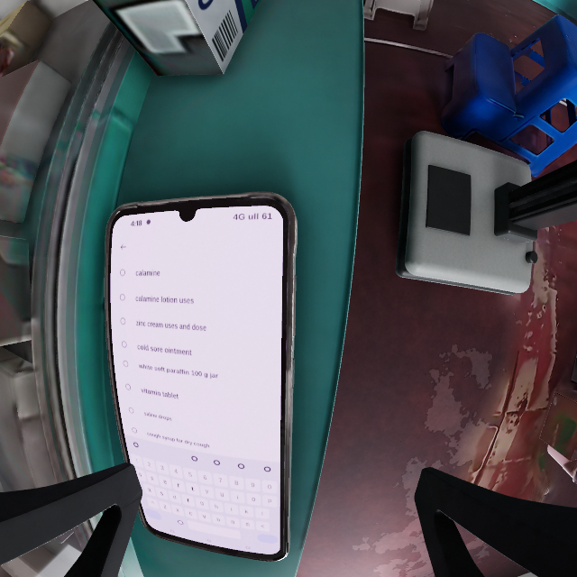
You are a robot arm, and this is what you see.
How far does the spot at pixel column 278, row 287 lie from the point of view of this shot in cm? 9.6 cm
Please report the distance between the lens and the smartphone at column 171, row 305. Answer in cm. 10.0 cm
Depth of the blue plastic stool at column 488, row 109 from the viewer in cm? 70.5 cm
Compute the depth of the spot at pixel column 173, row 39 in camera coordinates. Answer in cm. 8.2 cm
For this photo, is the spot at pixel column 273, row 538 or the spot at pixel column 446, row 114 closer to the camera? the spot at pixel column 273, row 538
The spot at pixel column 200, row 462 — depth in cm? 10.1 cm
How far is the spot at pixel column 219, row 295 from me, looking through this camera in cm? 9.8 cm
